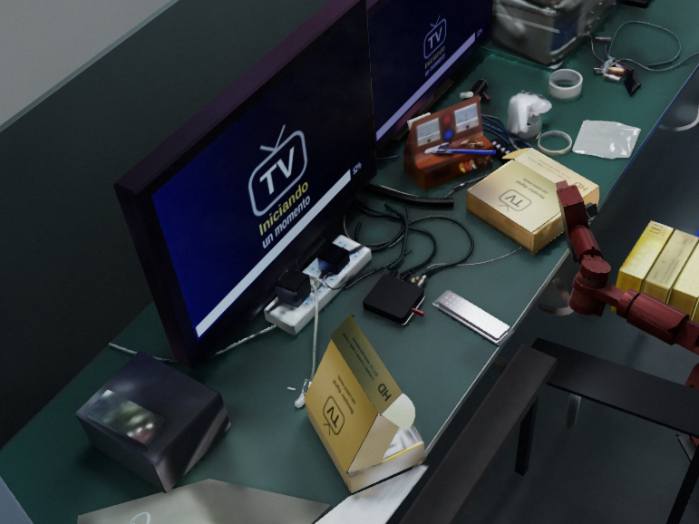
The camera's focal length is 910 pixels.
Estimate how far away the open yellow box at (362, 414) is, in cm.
176.2
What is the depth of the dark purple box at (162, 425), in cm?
185.8
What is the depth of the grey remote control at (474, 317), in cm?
208.5
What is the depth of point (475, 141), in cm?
232.6
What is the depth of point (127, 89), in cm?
179.4
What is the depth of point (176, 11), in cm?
182.3
